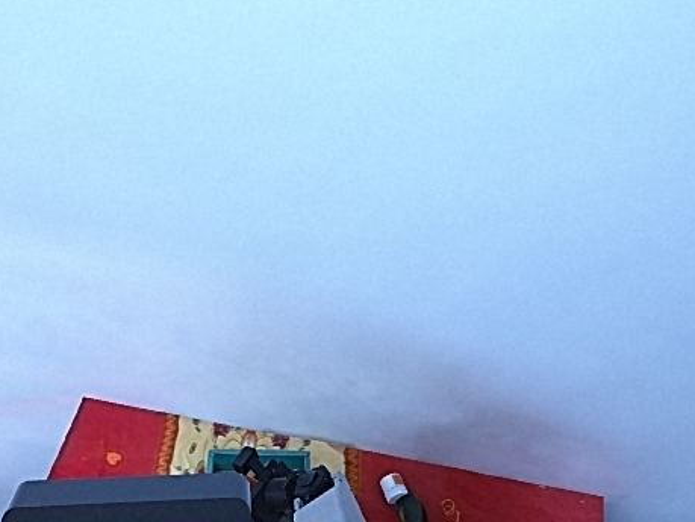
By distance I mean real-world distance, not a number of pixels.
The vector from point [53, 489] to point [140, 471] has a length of 3.6 ft.
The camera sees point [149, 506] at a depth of 2.2 ft.
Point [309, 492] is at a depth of 4.9 ft.
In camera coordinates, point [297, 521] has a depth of 4.8 ft.
